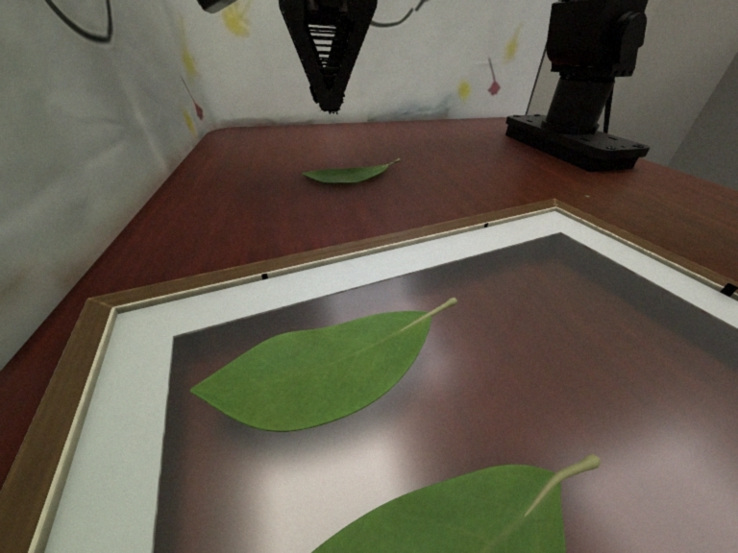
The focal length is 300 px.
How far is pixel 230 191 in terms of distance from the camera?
0.997 ft

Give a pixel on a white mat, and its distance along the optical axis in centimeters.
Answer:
(127, 417), 10.2 centimeters

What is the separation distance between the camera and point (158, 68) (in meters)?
0.355

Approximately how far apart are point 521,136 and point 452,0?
0.856 feet

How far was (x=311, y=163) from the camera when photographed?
1.230 feet

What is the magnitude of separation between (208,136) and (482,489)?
55.7 centimetres

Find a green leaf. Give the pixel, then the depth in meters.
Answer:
(332, 372), 0.117 meters

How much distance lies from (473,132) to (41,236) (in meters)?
0.551

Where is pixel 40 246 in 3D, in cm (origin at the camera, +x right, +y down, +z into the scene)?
(-18.6, -1.7, 17.0)

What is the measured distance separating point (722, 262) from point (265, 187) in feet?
1.254

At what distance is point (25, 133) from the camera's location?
17.3cm

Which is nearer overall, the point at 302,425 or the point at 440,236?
the point at 302,425

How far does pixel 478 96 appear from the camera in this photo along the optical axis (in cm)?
58.8

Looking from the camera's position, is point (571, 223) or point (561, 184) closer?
point (571, 223)

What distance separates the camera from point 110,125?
0.252 meters

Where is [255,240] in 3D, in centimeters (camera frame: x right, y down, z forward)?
(-8.8, -2.8, 23.1)

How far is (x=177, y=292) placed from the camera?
0.149 metres

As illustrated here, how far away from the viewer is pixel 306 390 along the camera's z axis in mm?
111

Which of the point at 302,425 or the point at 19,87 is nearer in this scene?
the point at 302,425
